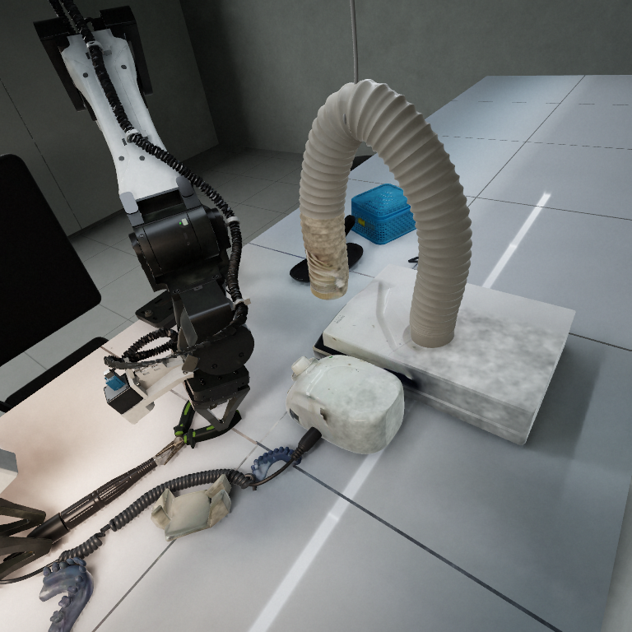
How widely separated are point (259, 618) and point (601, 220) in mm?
877

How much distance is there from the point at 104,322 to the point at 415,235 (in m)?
1.741

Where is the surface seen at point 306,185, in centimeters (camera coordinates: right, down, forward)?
(-1.1, -15.1, 48.6)

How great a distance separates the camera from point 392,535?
424 millimetres

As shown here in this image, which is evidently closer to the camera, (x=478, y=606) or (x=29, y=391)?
(x=478, y=606)

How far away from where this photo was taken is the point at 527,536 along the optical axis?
0.406 m

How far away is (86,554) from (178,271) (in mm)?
315

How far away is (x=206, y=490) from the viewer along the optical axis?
47.5 centimetres

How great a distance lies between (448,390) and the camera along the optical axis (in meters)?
0.496

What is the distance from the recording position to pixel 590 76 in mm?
1581

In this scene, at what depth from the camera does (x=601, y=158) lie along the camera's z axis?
1024 mm

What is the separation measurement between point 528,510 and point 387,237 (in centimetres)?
56.5

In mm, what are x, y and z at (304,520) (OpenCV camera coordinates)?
(-12, 218, 447)

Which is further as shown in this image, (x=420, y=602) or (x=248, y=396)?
(x=248, y=396)

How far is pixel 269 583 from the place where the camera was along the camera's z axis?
40.5cm

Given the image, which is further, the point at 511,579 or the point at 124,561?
the point at 124,561

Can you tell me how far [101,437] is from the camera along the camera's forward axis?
0.571m
